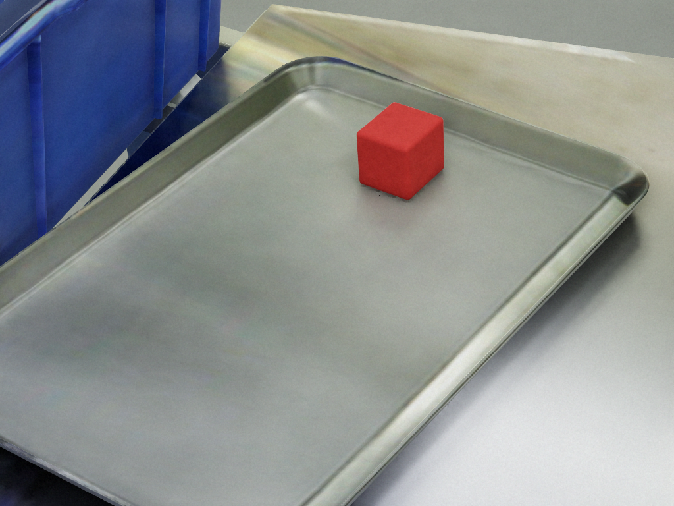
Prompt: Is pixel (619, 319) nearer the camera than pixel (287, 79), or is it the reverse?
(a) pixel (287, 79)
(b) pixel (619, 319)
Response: b

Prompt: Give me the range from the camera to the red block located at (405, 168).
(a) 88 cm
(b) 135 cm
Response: a

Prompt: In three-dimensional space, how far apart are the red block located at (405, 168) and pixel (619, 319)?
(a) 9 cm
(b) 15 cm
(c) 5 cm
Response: b

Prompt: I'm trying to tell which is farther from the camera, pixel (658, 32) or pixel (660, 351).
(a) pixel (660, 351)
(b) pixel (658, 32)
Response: b

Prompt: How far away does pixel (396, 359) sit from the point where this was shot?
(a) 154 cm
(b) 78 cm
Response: b

